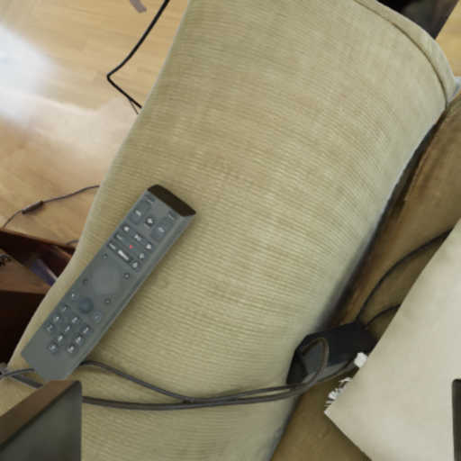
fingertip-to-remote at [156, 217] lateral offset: 7 centimetres to the left
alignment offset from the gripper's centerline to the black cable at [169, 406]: 6 centimetres to the left / 9 centimetres down
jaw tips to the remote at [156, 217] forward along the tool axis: 21 centimetres
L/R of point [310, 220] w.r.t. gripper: right
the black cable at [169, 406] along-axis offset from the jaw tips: 22 centimetres
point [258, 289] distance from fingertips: 24 centimetres
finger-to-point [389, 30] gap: 38 centimetres
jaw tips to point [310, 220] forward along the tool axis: 24 centimetres
